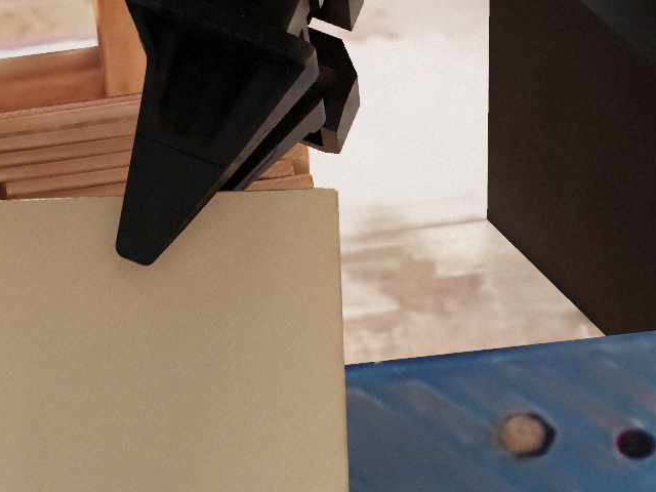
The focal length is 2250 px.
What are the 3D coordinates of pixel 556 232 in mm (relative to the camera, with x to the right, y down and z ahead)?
(107, -6, 1054)

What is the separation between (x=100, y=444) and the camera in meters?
0.63

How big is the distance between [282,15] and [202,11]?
0.02m

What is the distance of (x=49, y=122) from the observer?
2.708 feet

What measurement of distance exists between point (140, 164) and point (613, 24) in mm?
341

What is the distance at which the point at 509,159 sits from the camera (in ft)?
3.48

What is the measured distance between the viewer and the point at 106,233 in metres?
0.65

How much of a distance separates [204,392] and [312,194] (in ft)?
0.21

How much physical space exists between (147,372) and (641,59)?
0.35 m

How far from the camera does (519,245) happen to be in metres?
1.09

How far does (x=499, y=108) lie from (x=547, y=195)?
4.6 centimetres

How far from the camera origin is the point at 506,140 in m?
1.05

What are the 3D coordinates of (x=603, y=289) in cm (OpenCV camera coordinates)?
(12.7, 2.0, 103.9)

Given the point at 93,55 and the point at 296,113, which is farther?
the point at 93,55

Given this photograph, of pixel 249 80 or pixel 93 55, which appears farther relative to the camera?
pixel 93 55

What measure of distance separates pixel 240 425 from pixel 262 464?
0.50 inches

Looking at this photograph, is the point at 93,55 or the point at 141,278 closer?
the point at 141,278

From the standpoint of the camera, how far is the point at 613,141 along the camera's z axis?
3.175 ft

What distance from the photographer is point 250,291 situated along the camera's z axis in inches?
25.28

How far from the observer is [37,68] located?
40.14 inches

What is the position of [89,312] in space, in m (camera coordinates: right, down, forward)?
(-0.068, 0.019, 0.643)
